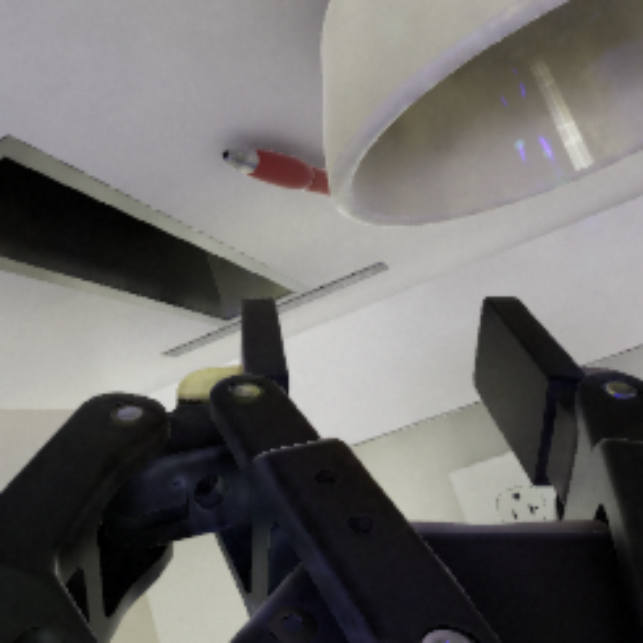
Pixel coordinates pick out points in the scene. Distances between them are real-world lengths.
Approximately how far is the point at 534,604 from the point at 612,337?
0.546 m

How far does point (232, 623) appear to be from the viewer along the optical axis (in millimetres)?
680

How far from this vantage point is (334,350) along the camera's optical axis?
2.162 ft

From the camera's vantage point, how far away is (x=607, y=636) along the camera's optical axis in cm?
8.8

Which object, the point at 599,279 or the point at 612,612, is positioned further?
the point at 599,279

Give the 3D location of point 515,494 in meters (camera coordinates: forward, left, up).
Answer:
(0.627, -0.143, -0.129)

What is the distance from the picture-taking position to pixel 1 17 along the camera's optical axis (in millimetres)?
180

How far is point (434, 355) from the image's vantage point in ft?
2.089

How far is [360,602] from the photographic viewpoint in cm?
8.0

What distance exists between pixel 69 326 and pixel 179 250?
100 mm

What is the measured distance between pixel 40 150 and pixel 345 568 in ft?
0.663

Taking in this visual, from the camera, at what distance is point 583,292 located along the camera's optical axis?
2.008 ft

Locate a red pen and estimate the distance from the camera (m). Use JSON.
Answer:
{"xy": [263, 164], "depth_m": 0.292}

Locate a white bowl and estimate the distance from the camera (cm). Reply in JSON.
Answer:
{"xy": [576, 51], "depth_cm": 25.2}

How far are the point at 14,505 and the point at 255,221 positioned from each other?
29.1 centimetres

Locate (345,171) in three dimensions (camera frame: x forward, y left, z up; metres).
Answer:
(0.185, -0.005, 0.035)

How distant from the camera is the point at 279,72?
25.3 centimetres
